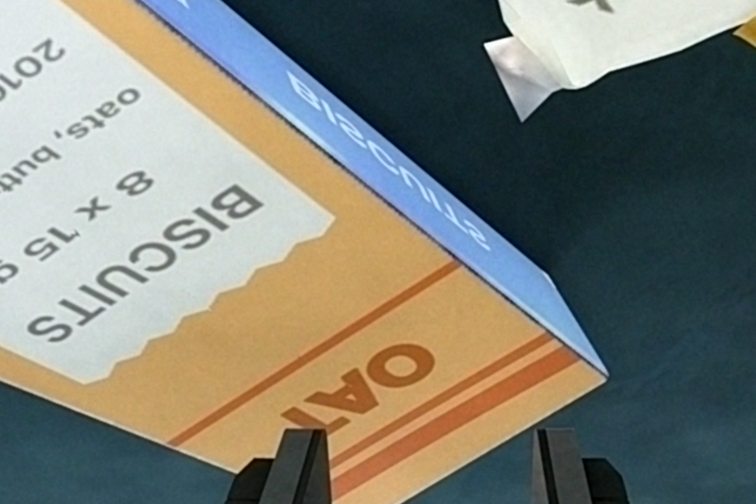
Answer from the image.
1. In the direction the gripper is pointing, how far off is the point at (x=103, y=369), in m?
~0.046 metres
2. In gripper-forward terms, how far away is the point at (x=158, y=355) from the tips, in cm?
~4.7 centimetres
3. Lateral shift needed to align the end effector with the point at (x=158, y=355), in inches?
2.4 inches to the left
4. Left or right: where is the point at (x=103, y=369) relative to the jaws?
left
